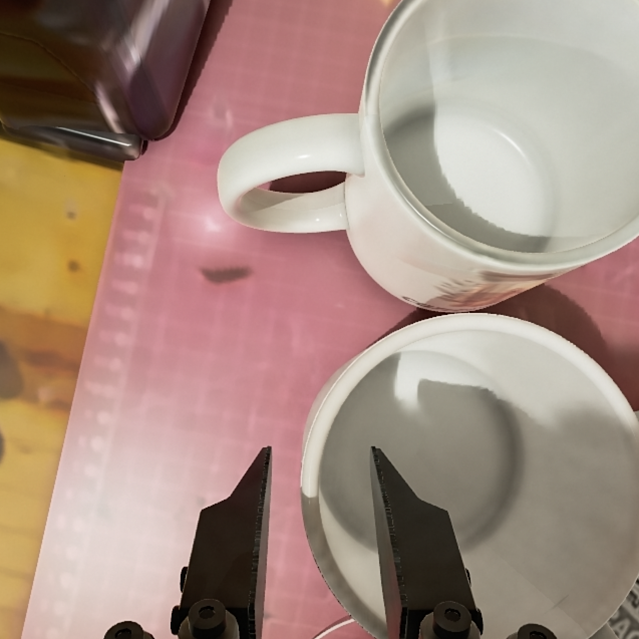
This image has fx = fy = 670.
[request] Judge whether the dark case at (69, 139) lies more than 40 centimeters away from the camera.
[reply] no
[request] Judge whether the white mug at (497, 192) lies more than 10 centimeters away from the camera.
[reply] yes
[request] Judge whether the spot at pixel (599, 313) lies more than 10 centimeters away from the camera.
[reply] yes
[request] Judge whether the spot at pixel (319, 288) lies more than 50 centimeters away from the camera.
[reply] no
